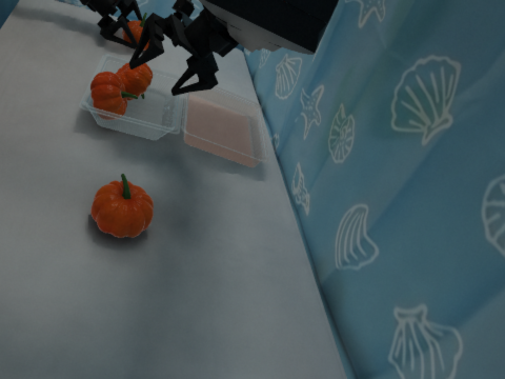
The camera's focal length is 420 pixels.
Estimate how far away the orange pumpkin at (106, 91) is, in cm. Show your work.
Physical span ≈ 7.7 cm
Edges: (92, 80), (126, 107)
Span in pixels = √((126 − 92)² + (107 − 80)²) = 43 px
Distance = focal length × physical span ÷ span in pixels = 420 × 7.7 ÷ 43 = 75.2 cm
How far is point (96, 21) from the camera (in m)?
1.119
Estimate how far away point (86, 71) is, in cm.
91.9
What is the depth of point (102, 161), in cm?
71.7
